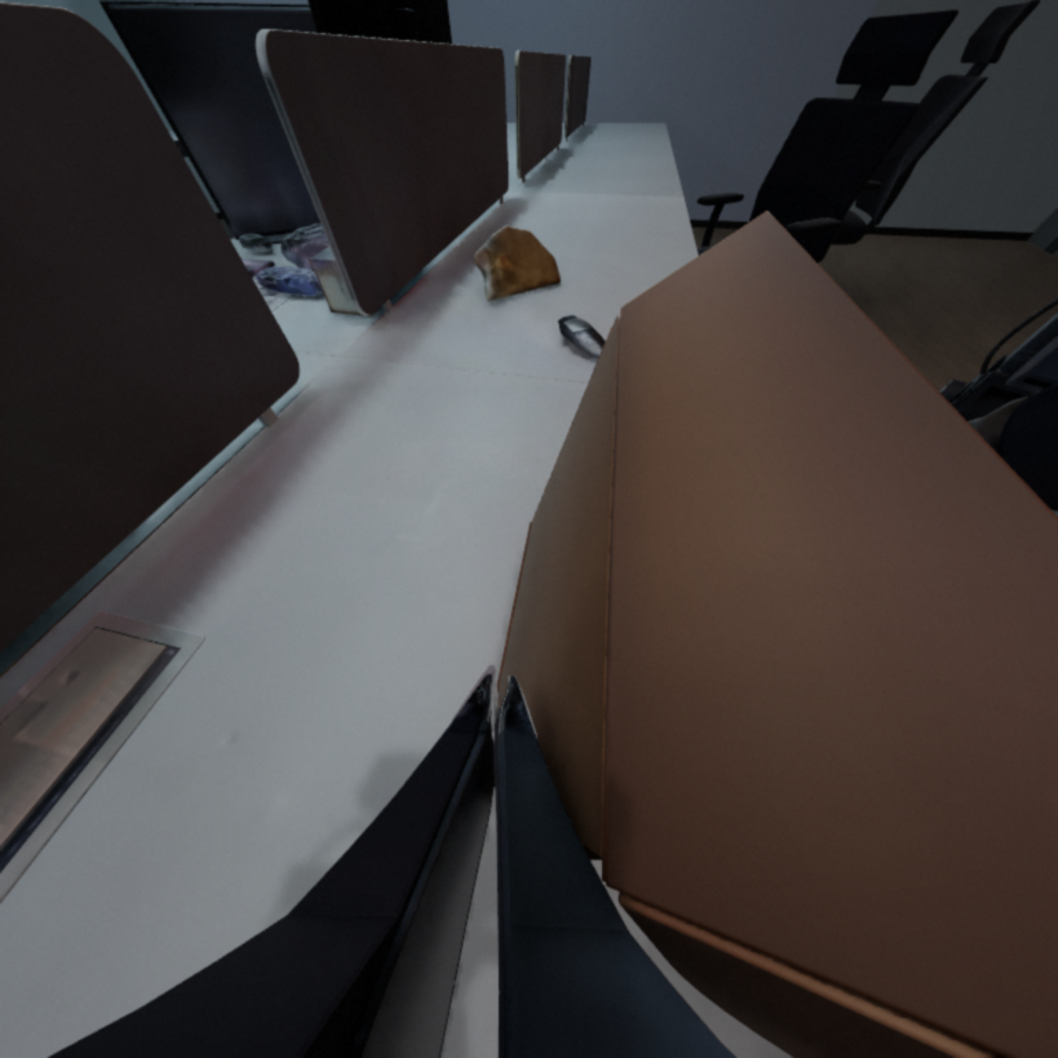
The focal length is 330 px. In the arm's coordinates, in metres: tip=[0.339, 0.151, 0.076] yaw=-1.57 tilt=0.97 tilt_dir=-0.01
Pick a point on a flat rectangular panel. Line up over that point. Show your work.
Flat rectangular panel: pixel (29, 765)
Spot straight below the gripper: (512, 710)
Error right in the image ≈ -0.386 m
Error up in the image ≈ -0.031 m
Image right, in the arm's axes = (cos(yaw), sin(yaw)) = (cos(-1.57), sin(-1.57)) = (0.001, -1.000)
Image up, in the arm's axes = (-sin(yaw), cos(yaw)) = (1.000, 0.001)
Move = error right * image right + error up * image up = -0.386 * (0.001, -1.000) + (-0.031) * (1.000, 0.001) = (-0.031, 0.386) m
Goal = tip + move = (0.339, 0.151) + (-0.031, 0.386) = (0.308, 0.537) m
Length of the move = sqrt((-0.031)^2 + 0.386^2) = 0.387 m
Lined up to begin with (within 0.02 m)? 0.387 >= 0.02, so no
